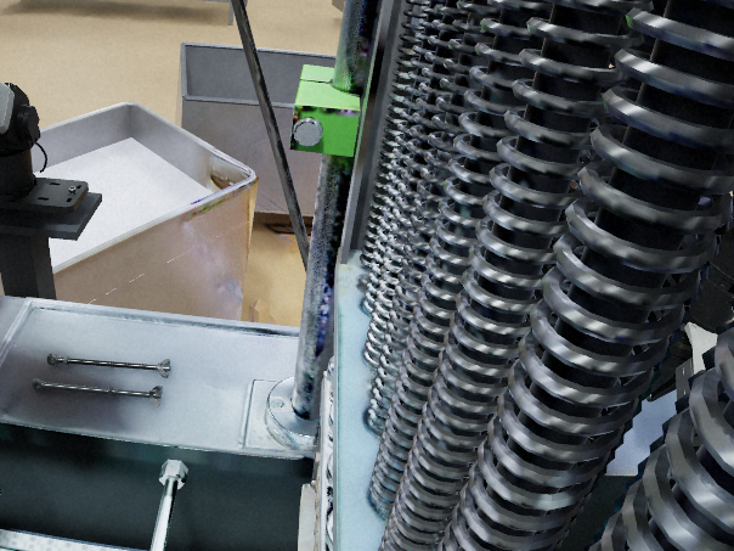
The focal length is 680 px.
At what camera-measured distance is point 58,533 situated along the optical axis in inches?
24.69

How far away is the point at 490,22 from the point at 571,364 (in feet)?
0.323

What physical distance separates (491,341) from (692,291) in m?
0.069

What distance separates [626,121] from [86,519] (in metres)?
0.672

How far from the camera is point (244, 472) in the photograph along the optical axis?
568 millimetres

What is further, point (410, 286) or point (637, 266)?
point (410, 286)

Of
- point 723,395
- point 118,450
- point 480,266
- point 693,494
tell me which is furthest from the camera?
point 118,450

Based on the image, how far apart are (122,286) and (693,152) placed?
4.868ft

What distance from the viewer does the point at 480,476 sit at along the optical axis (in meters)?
0.128

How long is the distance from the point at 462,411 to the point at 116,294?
1396 mm

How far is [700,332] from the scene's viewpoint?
1.786ft

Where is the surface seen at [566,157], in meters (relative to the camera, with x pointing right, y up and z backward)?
(0.040, 0.024, -0.130)

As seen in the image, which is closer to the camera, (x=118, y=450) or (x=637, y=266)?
(x=637, y=266)

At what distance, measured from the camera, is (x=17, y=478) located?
576mm

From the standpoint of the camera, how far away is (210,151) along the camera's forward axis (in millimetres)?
1788

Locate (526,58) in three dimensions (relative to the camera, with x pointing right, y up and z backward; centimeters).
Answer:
(3.0, 4.2, -12.3)

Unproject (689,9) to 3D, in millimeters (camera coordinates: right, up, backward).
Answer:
(40, 33, -73)

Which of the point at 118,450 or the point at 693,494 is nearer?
the point at 693,494

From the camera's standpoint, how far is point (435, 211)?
0.780 ft

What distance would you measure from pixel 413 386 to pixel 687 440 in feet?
0.530

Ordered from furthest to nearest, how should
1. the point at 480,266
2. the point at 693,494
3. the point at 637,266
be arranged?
1. the point at 480,266
2. the point at 637,266
3. the point at 693,494

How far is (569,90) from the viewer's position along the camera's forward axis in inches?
4.80

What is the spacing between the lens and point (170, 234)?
1501 mm
